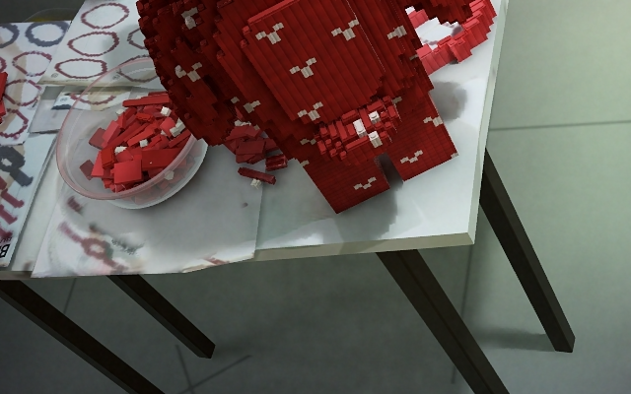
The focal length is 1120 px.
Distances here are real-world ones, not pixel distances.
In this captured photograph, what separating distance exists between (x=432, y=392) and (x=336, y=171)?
874 mm

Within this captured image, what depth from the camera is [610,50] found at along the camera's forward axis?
2.133 metres

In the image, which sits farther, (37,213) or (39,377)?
(39,377)

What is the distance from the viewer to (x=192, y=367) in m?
2.120

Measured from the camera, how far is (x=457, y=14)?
3.413ft

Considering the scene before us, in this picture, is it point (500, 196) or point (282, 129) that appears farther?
point (500, 196)

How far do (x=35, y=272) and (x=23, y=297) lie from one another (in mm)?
369

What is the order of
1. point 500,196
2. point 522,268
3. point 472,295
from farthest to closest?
point 472,295 → point 522,268 → point 500,196

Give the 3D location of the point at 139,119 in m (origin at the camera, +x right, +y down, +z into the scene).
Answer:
(-0.205, -0.090, 1.303)

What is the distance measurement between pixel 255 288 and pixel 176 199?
90.3 cm

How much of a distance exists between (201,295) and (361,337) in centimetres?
36.3

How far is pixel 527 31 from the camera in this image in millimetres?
2235

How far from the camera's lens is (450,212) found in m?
1.130

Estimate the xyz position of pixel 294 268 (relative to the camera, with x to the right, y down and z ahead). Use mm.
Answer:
(-41, 137, 2150)

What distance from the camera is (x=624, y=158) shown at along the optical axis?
2001 millimetres

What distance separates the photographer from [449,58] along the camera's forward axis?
1.226 metres

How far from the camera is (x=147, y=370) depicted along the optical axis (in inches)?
84.90
